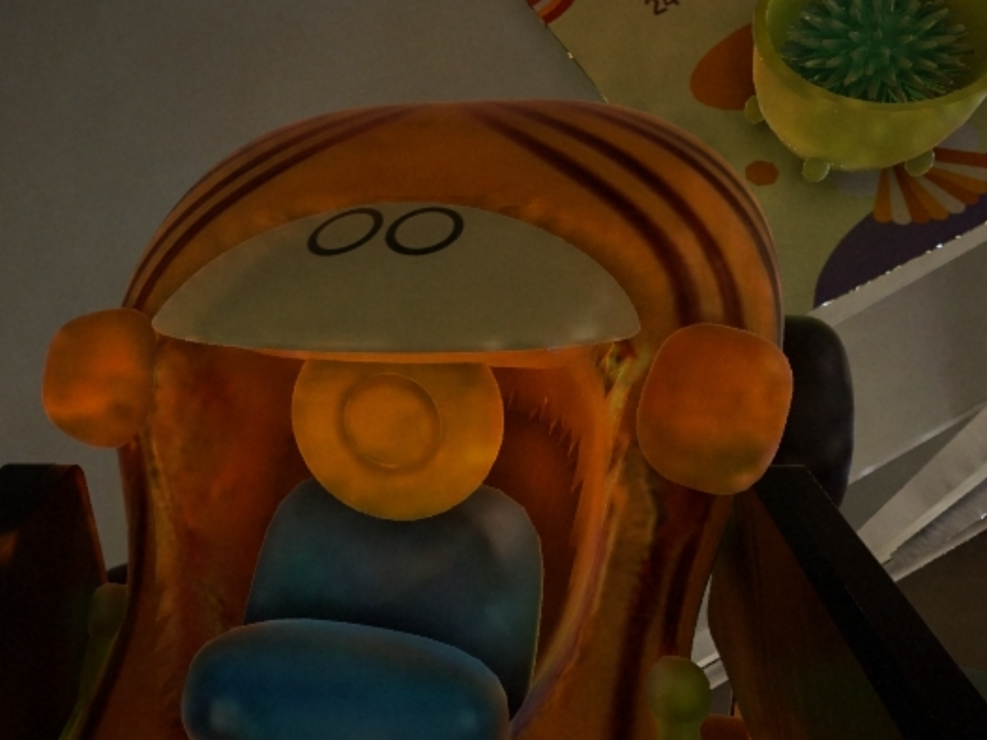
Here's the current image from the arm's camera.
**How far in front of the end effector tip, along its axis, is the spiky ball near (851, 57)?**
137 mm

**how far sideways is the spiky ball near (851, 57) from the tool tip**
103 mm to the right

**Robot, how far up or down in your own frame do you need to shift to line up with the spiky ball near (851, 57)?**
37 mm up

